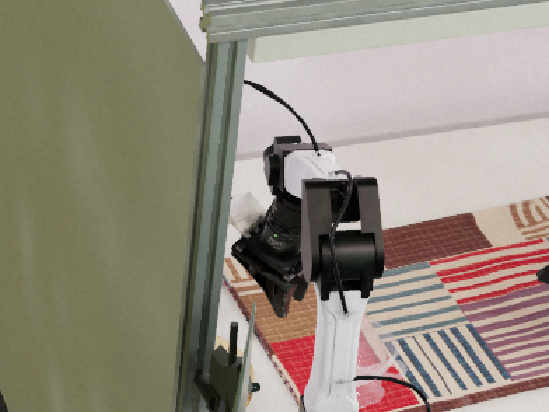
What's the distance from my viewpoint to the point at (455, 285)? 3.31 m
What's the distance from my viewpoint to the point at (181, 30)? 2.11 m
What's the distance from my viewpoint to the point at (51, 377)? 2.83 m
What's the distance from my viewpoint to the point at (65, 259)? 2.67 m
What's the distance from my viewpoint to the point at (192, 365)? 2.27 m
